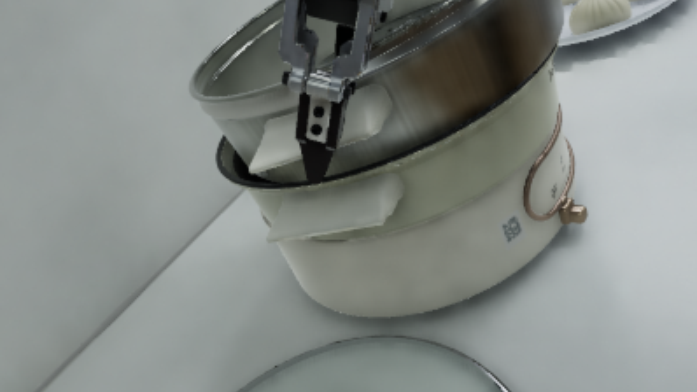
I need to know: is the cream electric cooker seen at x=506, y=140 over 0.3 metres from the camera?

Yes.

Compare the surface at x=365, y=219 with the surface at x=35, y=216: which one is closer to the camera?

The surface at x=365, y=219.

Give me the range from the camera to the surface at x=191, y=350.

About 0.516 metres.

